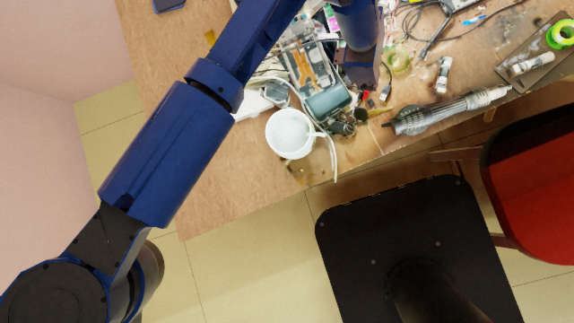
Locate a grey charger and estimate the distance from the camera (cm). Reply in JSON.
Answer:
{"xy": [274, 93], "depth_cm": 65.2}

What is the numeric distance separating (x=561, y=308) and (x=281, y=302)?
42.14 inches

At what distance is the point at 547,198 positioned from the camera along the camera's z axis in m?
0.800

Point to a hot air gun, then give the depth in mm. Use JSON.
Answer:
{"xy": [420, 114], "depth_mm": 599}

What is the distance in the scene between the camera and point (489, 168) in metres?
0.831

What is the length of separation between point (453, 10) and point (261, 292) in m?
1.239

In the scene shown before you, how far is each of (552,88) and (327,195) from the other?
0.972 metres

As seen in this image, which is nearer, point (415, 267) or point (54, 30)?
point (415, 267)

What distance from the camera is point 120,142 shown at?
1574 mm

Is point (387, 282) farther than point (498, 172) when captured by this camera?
Yes

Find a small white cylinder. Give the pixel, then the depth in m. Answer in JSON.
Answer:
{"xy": [518, 71], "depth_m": 0.583}

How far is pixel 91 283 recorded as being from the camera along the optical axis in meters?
0.228

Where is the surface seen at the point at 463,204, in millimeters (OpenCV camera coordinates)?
(517, 125, 949)

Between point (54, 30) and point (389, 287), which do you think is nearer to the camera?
point (389, 287)

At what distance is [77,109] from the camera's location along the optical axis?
162.9 cm

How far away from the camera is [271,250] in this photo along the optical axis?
1.411 meters

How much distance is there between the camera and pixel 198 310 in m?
1.448

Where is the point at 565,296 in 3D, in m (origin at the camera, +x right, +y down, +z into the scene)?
(1.043, 0.505, 1.210)

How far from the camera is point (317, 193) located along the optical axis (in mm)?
1394

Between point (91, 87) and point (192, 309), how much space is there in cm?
114.1

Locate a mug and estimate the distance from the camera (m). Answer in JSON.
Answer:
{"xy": [285, 139], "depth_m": 0.672}
